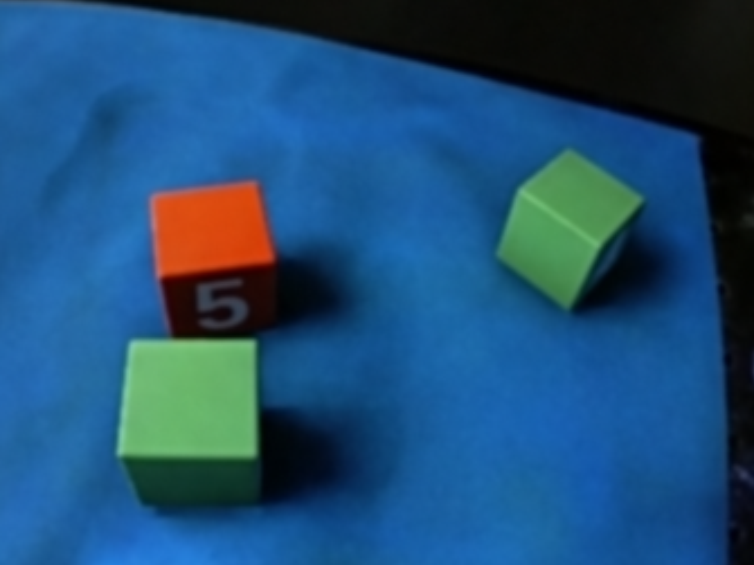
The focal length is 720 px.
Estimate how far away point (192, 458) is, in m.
0.144
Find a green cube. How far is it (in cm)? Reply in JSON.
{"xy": [169, 431], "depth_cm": 14.8}
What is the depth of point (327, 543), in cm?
16.1
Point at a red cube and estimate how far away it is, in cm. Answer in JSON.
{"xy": [214, 282], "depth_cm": 18.0}
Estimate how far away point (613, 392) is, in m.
0.189
